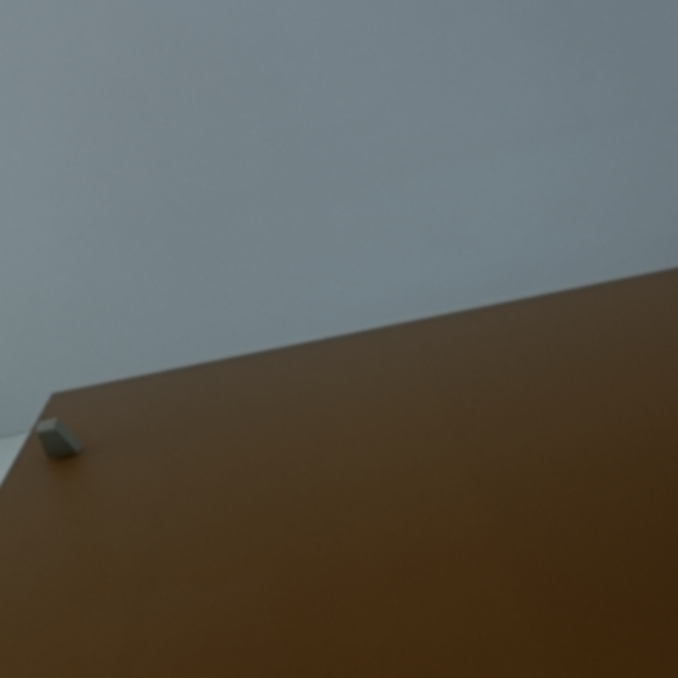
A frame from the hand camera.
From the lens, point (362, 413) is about 0.51 m away.
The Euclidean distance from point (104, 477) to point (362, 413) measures 0.13 m.
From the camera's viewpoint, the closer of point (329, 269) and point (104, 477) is point (104, 477).
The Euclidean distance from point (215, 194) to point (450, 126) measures 0.34 m.
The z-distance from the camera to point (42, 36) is 1.34 m.
